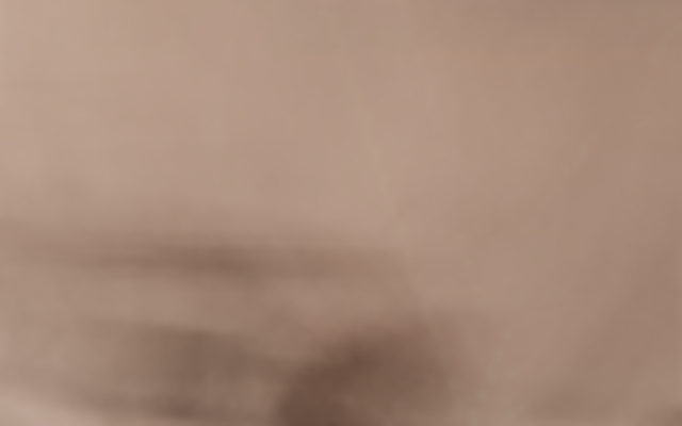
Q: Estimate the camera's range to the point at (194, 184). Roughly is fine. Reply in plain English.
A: Roughly 0.11 metres.
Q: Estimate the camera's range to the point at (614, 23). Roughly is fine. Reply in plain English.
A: Roughly 0.09 metres.
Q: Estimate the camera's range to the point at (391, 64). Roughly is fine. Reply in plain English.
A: Roughly 0.10 metres.
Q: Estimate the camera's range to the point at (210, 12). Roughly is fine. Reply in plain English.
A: Roughly 0.09 metres.
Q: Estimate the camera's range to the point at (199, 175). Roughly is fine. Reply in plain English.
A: Roughly 0.11 metres.
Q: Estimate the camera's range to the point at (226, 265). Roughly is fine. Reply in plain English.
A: Roughly 0.12 metres.
